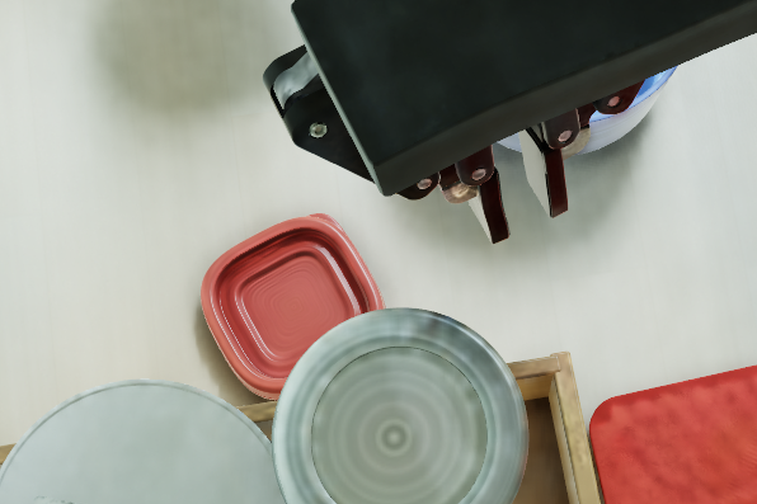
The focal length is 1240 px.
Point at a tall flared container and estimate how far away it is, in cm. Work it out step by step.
Pixel: (431, 422)
Edge pixels: (278, 399), (516, 493)
Apparent size = √((516 - 278)² + (493 - 399)²) = 256 px
Real size ≈ 6.2 cm
Depth = focal length × real size / apparent size = 1240 × 6.2 / 256 = 30.0 cm
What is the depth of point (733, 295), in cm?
51.7
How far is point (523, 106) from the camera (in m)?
0.241
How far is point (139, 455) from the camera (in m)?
0.349
